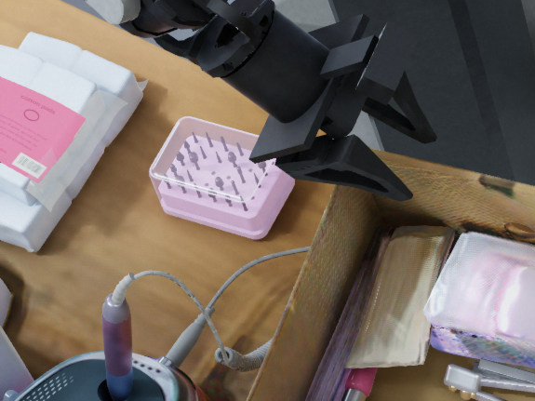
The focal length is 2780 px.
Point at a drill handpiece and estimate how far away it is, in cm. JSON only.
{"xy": [115, 314], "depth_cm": 177.3}
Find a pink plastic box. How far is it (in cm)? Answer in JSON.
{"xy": [266, 230], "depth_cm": 197.9}
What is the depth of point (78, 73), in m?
2.045
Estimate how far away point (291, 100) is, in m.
1.778
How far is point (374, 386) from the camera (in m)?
1.903
